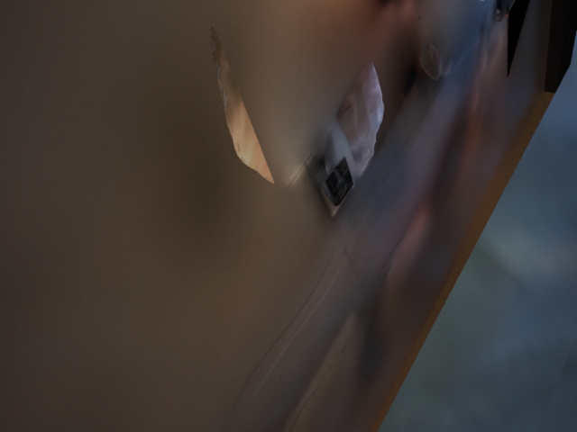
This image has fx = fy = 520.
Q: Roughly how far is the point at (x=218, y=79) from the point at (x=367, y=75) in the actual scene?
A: 16.3 inches.
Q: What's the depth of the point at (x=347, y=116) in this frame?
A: 40.3 inches.
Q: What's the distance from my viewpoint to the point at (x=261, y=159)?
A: 33.9 inches.
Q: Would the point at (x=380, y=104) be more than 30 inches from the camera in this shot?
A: Yes.
